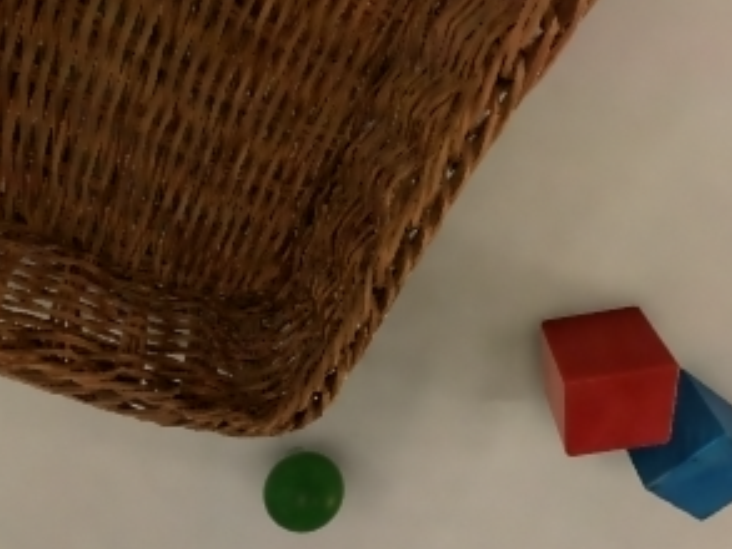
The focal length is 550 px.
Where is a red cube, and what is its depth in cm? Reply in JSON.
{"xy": [618, 355], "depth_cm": 24.4}
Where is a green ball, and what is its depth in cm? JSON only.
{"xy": [308, 475], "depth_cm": 29.0}
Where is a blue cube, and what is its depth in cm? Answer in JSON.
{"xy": [728, 450], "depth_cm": 26.6}
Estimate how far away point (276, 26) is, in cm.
17.8
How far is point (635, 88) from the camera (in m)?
0.214
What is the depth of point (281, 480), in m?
0.289
